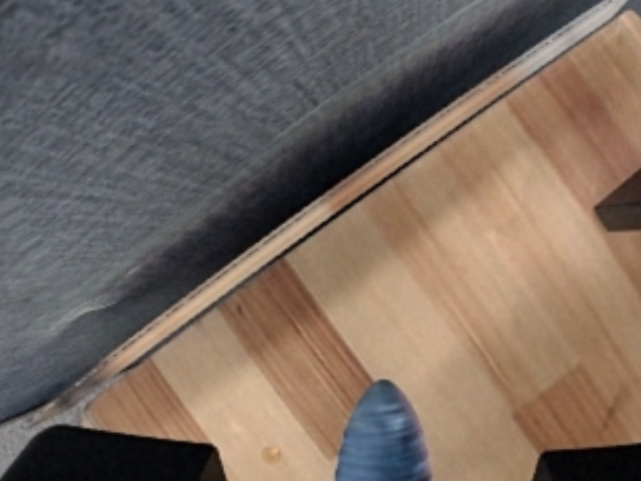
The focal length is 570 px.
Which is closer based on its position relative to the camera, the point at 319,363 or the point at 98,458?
the point at 98,458

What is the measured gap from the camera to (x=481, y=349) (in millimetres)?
184

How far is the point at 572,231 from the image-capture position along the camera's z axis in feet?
0.60

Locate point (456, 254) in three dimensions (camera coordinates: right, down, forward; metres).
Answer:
(0.045, 0.005, 0.186)

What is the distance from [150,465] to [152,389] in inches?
6.32

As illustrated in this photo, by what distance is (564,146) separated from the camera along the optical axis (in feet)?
0.60

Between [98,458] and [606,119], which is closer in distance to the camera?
[98,458]

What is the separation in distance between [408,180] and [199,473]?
153 mm

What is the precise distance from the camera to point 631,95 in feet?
0.59

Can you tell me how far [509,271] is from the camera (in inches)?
7.24

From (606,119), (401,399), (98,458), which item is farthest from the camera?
(606,119)

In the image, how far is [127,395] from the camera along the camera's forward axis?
19.8 centimetres

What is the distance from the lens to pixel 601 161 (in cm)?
18.1

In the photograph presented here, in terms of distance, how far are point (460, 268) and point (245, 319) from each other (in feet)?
0.24

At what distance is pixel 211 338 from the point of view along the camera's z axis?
19.5 centimetres

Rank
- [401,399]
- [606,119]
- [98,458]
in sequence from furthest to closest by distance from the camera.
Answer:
1. [606,119]
2. [401,399]
3. [98,458]

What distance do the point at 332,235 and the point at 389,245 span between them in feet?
0.06

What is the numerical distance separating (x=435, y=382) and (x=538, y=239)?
60 mm

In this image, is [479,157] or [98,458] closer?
[98,458]

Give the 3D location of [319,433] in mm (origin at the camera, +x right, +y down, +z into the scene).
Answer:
(-1, 66, 190)

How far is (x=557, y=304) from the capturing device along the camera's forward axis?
182 mm

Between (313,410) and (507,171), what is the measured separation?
0.343ft

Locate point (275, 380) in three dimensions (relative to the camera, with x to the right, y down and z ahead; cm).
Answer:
(-1.6, 4.8, 19.2)
